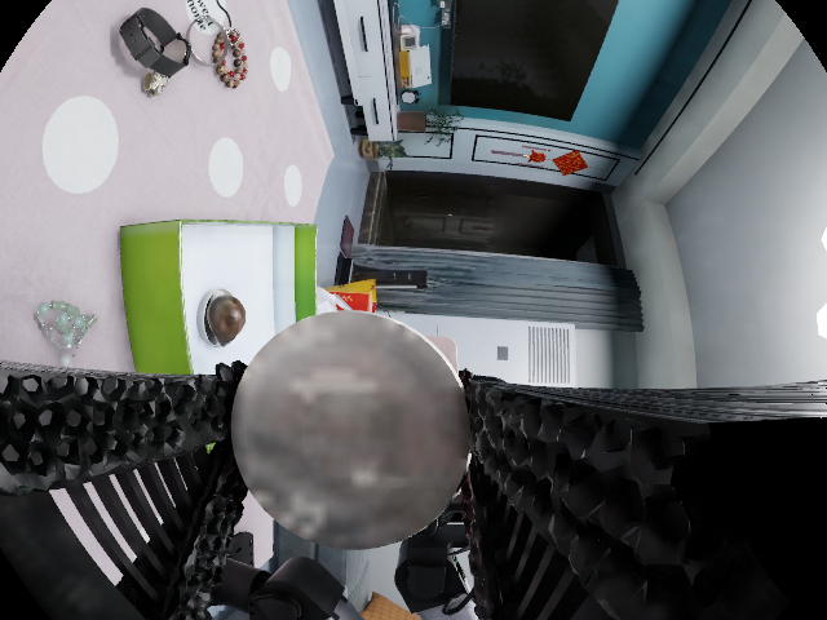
Question: What's the spacing between the jaw tips and the black wristwatch @ x=171, y=53 in cm?
Answer: 31.4 cm away.

Question: Which way must you shift to be aligned with the silver bangle @ x=193, y=57: left or right?
Answer: Looks like left.

Question: Side offset from my fingertips to the brown fruit @ x=226, y=322 in cm?
Answer: For the brown fruit @ x=226, y=322: 17.3 cm to the left.

Question: How far off is the brown fruit @ x=226, y=322 from whoever took this picture in cm?
Answer: 29.3 cm or so.

Question: How far to go forward till I'm level with the silver bangle @ x=193, y=57 in cm?
Answer: 17.0 cm or so.

